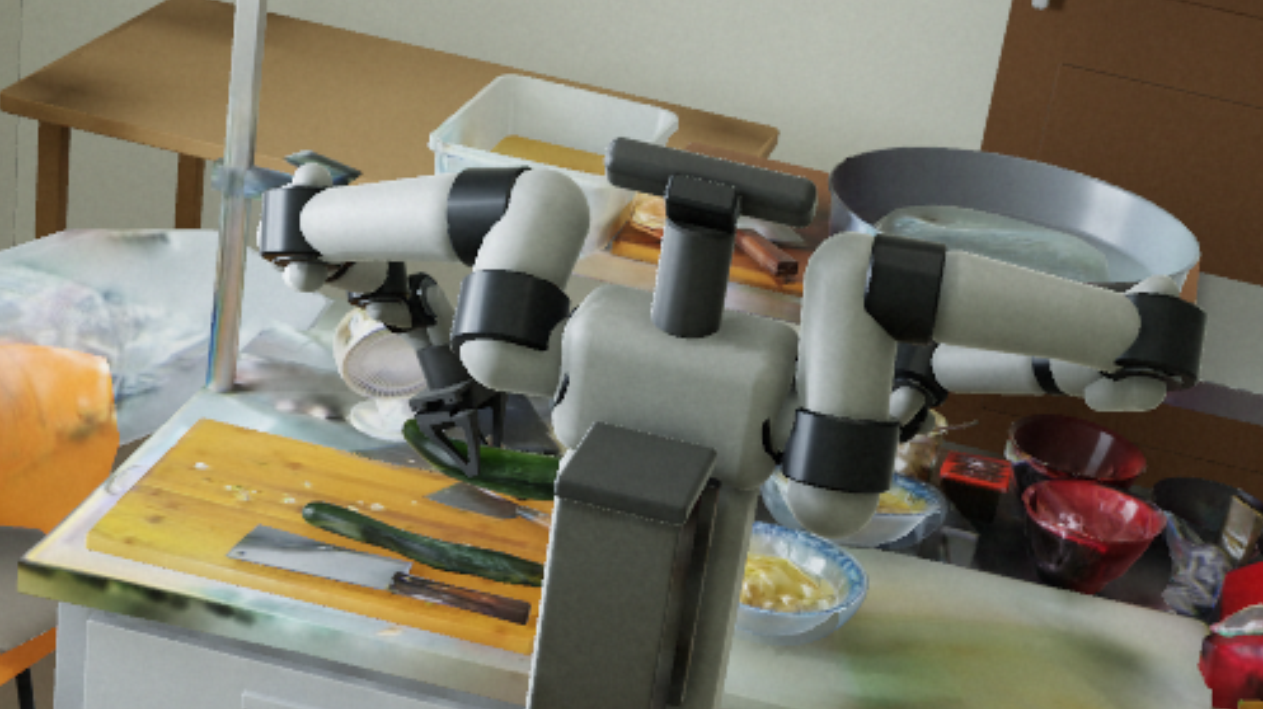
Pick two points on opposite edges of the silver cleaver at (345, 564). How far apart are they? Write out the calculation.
Real span: about 32.7 cm
Opposite edges: (241, 540), (531, 607)
Apparent span = sqrt((531 - 241)^2 + (607 - 540)^2) = 298 px
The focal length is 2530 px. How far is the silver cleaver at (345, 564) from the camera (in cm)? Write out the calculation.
Depth = focal length * real span / apparent span = 2530 * 32.7 / 298 = 277.6 cm
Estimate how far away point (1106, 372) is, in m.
2.17
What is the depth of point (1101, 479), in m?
3.09
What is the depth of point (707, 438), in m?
2.15
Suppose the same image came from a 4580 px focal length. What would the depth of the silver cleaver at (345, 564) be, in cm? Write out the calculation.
Depth = focal length * real span / apparent span = 4580 * 32.7 / 298 = 502.6 cm
